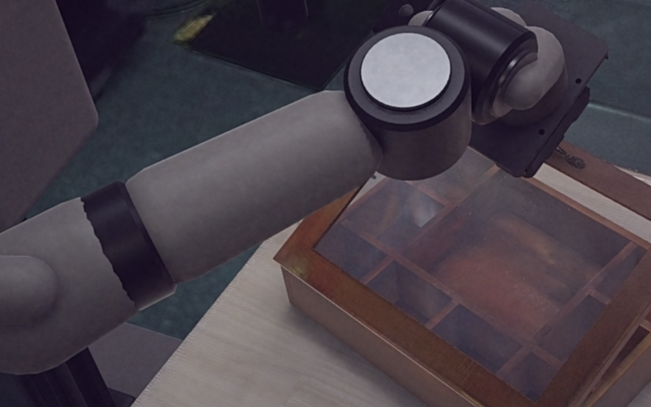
- depth to point (402,340) (m): 0.798
- camera depth of point (595,405) (m): 0.758
- point (329,267) depth (from camera) (m): 0.847
- point (45,237) depth (m): 0.545
- line length point (106,401) to point (45,237) (m): 0.862
- point (106,401) camera distance (m): 1.368
